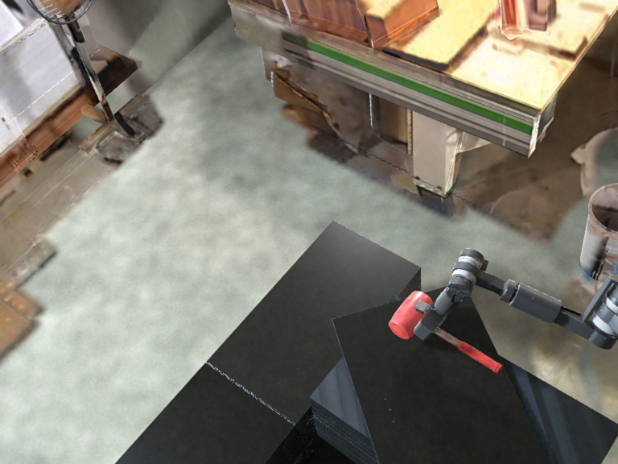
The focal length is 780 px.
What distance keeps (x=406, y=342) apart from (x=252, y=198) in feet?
5.73

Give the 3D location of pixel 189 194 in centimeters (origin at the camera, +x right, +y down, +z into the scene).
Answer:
(-57.9, -18.1, 379.3)

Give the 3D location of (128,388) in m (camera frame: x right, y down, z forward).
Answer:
(-0.737, 0.638, 3.194)

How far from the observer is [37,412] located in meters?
3.18

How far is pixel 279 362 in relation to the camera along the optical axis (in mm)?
2510

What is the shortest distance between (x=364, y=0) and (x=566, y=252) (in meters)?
1.37

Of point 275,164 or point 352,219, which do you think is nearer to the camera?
point 352,219

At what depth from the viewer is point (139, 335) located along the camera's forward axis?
10.963 feet

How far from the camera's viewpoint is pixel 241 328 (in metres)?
2.60

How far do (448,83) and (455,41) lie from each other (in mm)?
240

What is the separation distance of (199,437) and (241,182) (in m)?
1.66

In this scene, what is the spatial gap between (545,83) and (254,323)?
137.9 cm

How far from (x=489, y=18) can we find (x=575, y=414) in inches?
69.20

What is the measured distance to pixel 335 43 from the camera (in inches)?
124.99

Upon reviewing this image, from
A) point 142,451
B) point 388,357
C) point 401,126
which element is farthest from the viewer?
point 401,126

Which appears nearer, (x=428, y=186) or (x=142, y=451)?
(x=142, y=451)

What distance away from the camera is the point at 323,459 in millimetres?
2605

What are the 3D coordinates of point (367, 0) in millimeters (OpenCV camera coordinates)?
(247, -978, 3310)

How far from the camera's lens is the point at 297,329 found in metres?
2.57

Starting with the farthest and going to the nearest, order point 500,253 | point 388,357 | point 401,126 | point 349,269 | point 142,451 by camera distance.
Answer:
1. point 401,126
2. point 500,253
3. point 349,269
4. point 142,451
5. point 388,357

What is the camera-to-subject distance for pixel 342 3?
320.9 cm

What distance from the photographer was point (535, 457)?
1902 mm

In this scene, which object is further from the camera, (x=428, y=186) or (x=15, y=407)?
(x=428, y=186)
